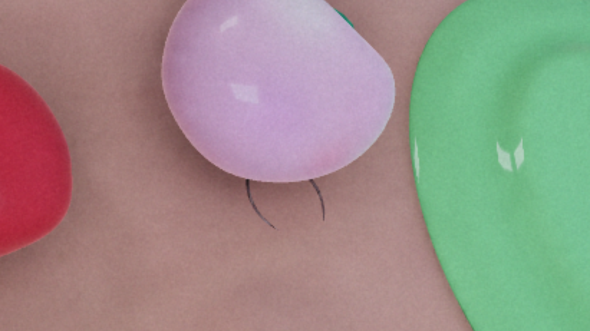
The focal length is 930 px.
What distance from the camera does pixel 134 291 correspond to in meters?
0.252

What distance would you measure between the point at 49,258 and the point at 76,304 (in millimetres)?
14

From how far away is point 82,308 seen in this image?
0.245m

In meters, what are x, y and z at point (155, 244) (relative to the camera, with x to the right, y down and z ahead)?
(-0.039, 0.022, 0.259)

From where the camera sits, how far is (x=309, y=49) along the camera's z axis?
23.4 cm

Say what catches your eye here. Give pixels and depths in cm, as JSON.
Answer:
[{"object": "light pink peach", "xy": [287, 115], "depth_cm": 23.5}]

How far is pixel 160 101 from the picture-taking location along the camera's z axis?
0.274 metres

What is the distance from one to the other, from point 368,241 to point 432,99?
0.054m

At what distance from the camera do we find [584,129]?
0.308m

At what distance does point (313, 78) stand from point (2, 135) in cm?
7.8

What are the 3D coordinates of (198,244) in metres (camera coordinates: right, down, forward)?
(-0.027, 0.023, 0.263)

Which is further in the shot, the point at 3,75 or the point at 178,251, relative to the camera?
the point at 178,251

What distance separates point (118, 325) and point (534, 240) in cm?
13.1

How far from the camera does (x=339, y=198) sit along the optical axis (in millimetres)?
285

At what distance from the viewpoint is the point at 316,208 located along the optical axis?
0.281 meters

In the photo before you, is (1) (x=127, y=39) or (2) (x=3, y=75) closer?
(2) (x=3, y=75)

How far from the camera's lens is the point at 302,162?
24.5 cm
